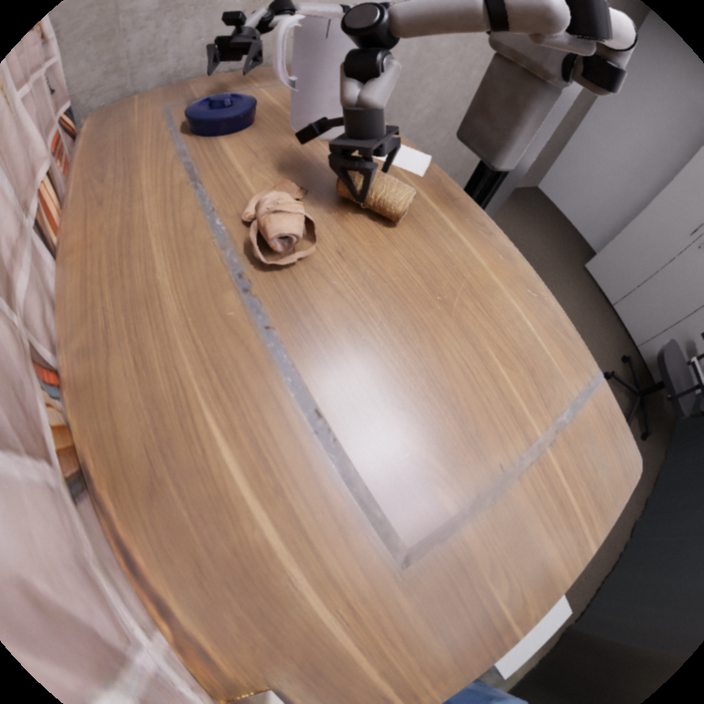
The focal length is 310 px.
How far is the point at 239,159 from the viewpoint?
0.466 m

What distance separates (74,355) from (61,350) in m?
0.027

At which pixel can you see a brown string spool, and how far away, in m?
(396, 197), 0.411 m

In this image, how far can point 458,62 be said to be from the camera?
0.961m

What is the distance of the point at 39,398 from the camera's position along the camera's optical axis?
186 millimetres

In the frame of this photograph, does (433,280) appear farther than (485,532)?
Yes

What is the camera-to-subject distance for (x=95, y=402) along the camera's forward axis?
270 millimetres

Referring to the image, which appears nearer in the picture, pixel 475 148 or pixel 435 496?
pixel 435 496

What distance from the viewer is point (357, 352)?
358mm

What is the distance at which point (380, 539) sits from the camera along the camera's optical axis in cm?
27.9

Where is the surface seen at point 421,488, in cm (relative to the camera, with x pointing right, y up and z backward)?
(7.4, -14.5, -30.9)

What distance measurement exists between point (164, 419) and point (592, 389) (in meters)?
0.613

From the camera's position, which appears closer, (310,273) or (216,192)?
(310,273)

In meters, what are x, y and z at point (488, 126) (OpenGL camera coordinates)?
(0.324, 0.536, -0.564)

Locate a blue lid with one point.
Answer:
(208,116)

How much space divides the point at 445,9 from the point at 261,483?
56.1 cm

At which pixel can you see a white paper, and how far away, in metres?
[423, 161], 0.562 metres

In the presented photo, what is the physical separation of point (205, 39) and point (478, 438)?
1.209 meters

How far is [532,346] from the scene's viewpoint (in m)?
0.418

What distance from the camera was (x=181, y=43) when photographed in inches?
19.60
